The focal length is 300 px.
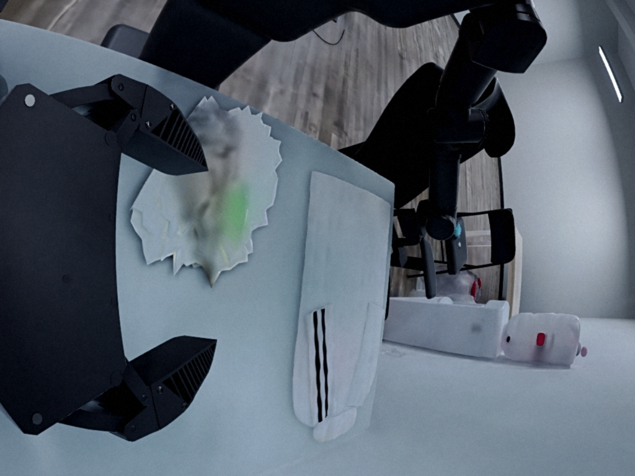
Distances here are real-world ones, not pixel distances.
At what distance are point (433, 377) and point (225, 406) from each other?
1014 millimetres

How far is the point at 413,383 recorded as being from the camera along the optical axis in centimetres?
100.2

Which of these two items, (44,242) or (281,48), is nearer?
(44,242)

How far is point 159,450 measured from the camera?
0.950 ft

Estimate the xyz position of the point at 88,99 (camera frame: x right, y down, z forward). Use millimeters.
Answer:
(-78, -47, 71)

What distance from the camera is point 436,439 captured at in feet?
1.857

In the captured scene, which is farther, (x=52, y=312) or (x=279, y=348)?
(x=279, y=348)

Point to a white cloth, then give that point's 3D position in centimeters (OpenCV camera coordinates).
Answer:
(346, 243), at (5.4, 1.0, 53.6)

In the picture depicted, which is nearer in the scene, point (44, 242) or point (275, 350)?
point (44, 242)

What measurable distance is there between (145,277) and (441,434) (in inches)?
29.22

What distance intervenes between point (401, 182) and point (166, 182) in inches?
36.35

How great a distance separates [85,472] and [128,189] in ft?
1.239

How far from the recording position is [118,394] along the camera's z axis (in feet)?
0.277

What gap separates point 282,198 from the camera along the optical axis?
459 millimetres

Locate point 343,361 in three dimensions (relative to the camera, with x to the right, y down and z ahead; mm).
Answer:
(49, 234, 525)

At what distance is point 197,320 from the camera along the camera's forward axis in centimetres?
35.4

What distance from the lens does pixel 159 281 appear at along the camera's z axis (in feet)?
1.054

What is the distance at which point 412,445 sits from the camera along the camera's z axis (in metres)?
0.540
